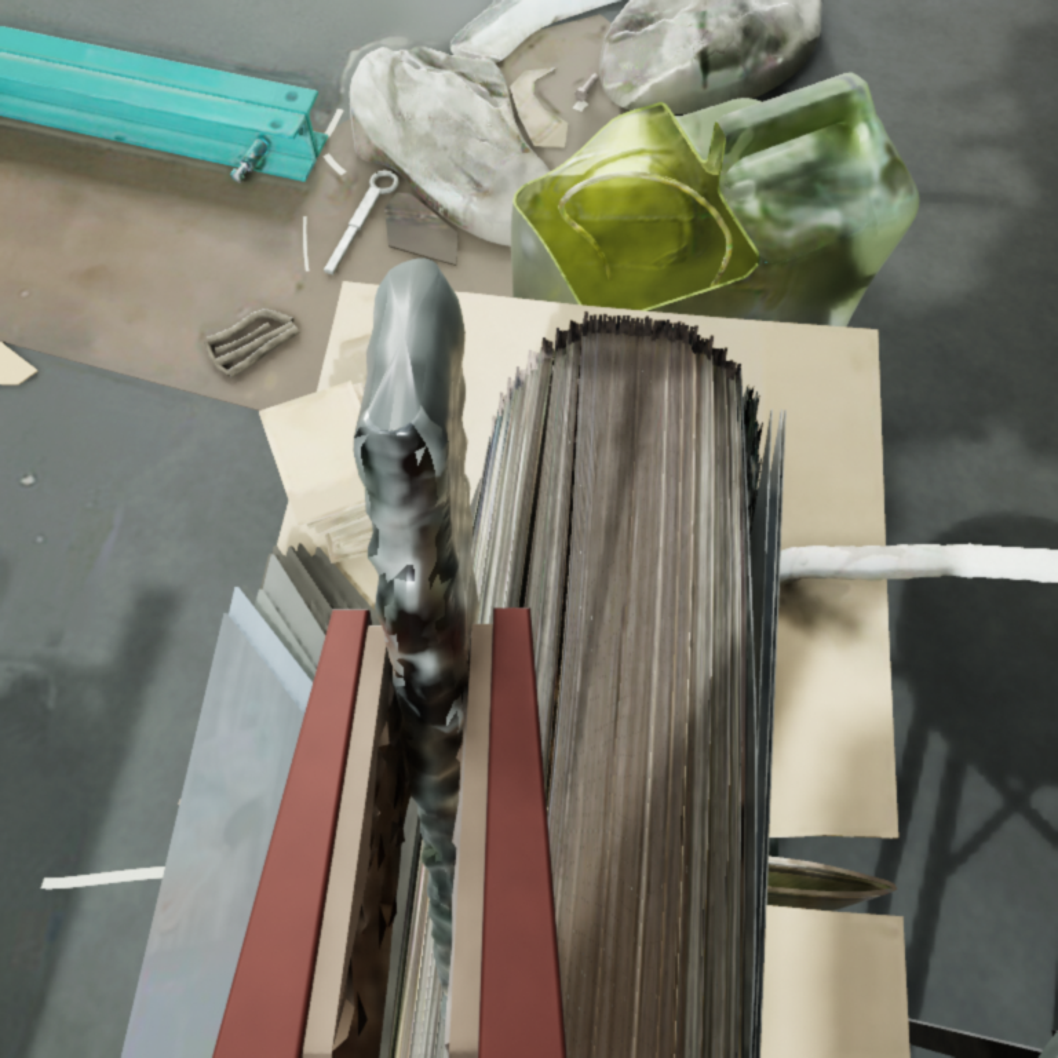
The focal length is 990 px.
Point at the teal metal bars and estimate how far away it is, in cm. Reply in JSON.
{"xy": [134, 112], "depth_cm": 133.8}
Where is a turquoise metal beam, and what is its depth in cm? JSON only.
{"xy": [171, 70], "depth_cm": 129.8}
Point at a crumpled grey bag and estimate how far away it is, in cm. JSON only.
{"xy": [477, 171], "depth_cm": 125.2}
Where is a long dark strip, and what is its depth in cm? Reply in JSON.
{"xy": [436, 515], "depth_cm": 7.5}
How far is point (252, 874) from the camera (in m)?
0.376
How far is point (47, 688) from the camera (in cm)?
101.5
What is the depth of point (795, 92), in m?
0.774
